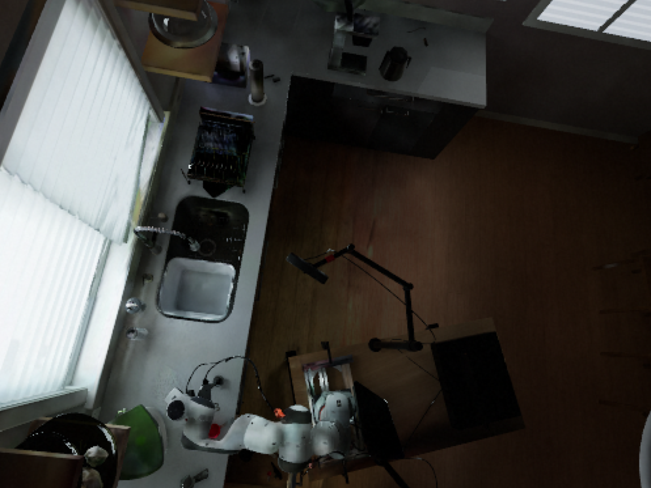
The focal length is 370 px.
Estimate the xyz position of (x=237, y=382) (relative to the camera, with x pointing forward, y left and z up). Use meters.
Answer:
(1.856, 0.438, -0.688)

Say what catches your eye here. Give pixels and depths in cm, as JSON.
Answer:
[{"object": "white dish tub", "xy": [204, 278], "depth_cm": 217.4}, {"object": "dish rack", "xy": [232, 155], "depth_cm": 203.1}, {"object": "upright cylinder", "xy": [257, 93], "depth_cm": 216.5}]

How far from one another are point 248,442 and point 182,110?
182.6 cm

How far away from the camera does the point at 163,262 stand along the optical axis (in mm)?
1948

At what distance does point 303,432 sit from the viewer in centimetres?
132.4

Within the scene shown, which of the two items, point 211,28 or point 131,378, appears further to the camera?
point 131,378

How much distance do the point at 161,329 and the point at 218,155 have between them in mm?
992

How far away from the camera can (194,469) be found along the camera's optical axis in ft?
5.701

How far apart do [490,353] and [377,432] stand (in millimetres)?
749

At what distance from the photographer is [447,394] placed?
6.648 ft

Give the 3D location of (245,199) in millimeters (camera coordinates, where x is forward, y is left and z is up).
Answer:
(2099, 455, 255)

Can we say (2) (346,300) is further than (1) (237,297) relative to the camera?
Yes

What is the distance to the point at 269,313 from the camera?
112.15 inches

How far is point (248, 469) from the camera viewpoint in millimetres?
1907

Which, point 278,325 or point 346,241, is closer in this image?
point 278,325

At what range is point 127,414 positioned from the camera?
5.103 ft

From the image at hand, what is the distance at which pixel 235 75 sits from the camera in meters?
2.152

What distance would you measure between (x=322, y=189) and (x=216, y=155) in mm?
1223
